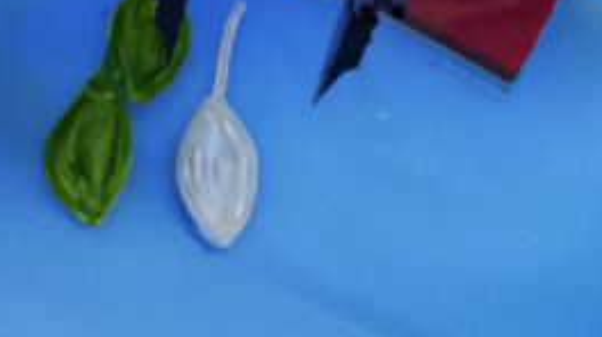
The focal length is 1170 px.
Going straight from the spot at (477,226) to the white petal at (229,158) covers 13.5 cm.
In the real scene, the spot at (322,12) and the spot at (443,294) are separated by 16.8 cm, point to point.
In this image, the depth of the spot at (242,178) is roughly 58.1 cm.
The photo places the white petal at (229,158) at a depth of 58.4 cm.
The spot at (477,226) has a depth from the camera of 60.9 cm.
